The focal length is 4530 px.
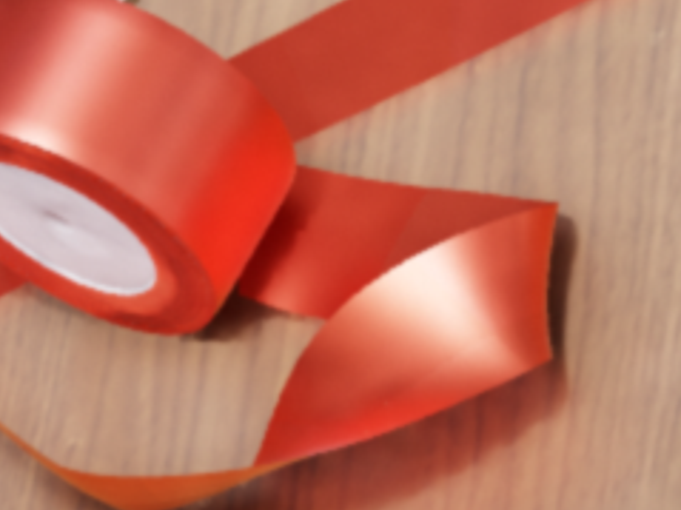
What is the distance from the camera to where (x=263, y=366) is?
3.557 feet

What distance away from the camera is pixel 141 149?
105.0 centimetres

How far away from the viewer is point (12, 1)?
1.073 m

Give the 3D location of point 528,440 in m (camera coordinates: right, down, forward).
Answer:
(0.043, 0.042, 1.026)

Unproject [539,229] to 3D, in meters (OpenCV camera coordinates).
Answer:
(0.046, -0.006, 1.037)

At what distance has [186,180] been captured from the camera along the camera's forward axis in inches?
41.56

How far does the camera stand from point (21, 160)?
3.474 ft

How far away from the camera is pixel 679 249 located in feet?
3.410

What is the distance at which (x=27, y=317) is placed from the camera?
3.734ft

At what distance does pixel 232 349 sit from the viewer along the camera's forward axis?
1.093 m

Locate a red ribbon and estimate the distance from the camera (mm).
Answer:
(101, 115), 1050 mm
